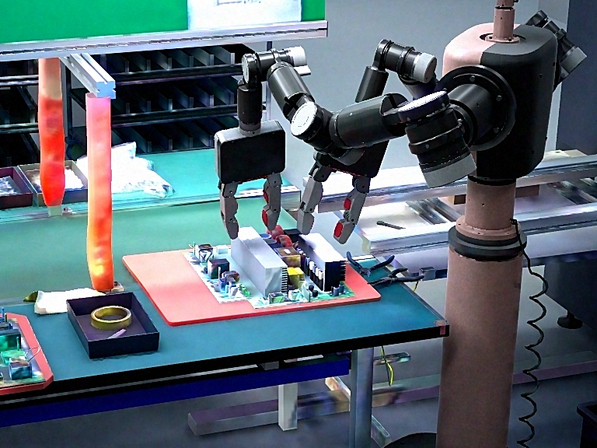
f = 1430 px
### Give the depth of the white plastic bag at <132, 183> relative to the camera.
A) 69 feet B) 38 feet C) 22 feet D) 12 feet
D)

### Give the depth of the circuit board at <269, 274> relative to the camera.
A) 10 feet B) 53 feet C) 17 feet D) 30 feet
A)

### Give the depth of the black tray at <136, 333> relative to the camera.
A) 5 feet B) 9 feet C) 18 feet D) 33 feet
B)

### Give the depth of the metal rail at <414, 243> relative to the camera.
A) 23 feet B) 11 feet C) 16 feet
B)

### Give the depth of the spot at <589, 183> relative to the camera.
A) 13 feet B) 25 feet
A)

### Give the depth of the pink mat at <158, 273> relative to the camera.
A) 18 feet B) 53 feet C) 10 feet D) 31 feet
C)

